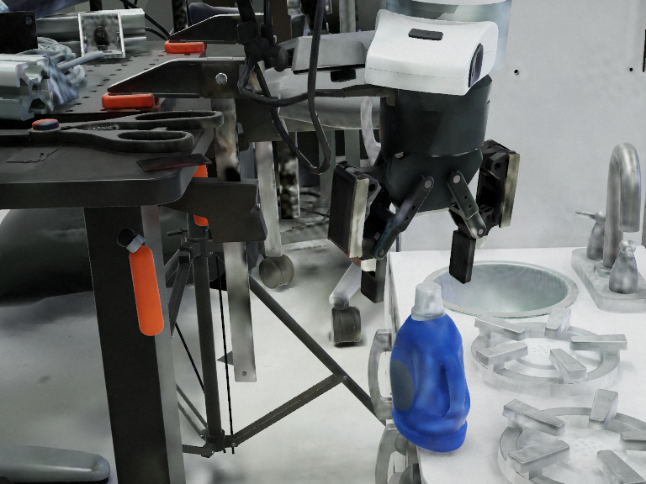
Prompt: Which is farther from the spot the photo was taken from, the blue bottle at pixel (437, 384) or the spot at pixel (303, 7)? Use a full sentence.
Response: From the camera's viewpoint, the farther of the blue bottle at pixel (437, 384) and the spot at pixel (303, 7) is the spot at pixel (303, 7).

Prompt: Between the faucet spout at pixel (628, 167) and the spot at pixel (182, 165), what's closest to the camera? Use a full sentence.
Response: For the faucet spout at pixel (628, 167) versus the spot at pixel (182, 165), closer to the camera is the spot at pixel (182, 165).

Prompt: What distance separates the grey chair at pixel (346, 313) from the camera? Use a full sentence.
Response: Relative to the camera, the grey chair at pixel (346, 313) sits at a depth of 201.5 cm.

Prompt: How far is the blue bottle at pixel (437, 384) away from the faucet spout at pixel (628, 167)? Use a full sentence.
Response: As the crow flies, the blue bottle at pixel (437, 384) to the faucet spout at pixel (628, 167) is 34.5 cm.

Prompt: What distance is the black scissors at pixel (138, 128) from the camera at? Use a full sentence.
Response: The camera is separated from the black scissors at pixel (138, 128) by 69.4 cm.

Prompt: What distance separates the spot at pixel (320, 386) from the camera? Use a full sentence.
Response: The scene depth at the spot at pixel (320, 386) is 156.3 cm.

Prompt: Can you tell me which is farther away, the spot at pixel (638, 9) or the spot at pixel (256, 36)? Use a full sentence.
Response: Measured from the camera, the farther of the spot at pixel (638, 9) and the spot at pixel (256, 36) is the spot at pixel (638, 9).

Prompt: What's the distance from my viewpoint to the spot at pixel (96, 481)? Use a full sentence.
Response: The spot at pixel (96, 481) is at a depth of 156.3 cm.

